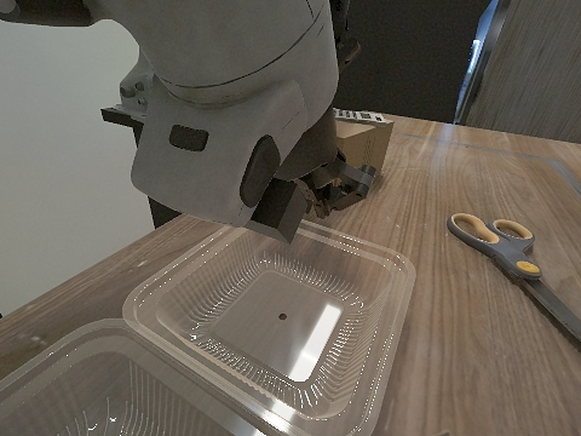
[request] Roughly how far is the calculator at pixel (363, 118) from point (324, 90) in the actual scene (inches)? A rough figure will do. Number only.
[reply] 11
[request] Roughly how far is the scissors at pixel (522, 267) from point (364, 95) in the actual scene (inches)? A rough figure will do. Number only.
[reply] 76
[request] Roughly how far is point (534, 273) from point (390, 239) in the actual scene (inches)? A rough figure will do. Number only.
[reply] 5
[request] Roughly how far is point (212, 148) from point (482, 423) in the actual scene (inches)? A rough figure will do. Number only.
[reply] 8
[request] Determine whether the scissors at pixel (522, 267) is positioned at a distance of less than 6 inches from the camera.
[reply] nope
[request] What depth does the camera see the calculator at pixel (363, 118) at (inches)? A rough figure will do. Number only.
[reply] 15
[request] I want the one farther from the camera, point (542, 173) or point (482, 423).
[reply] point (542, 173)
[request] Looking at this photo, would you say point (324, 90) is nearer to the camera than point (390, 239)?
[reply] yep
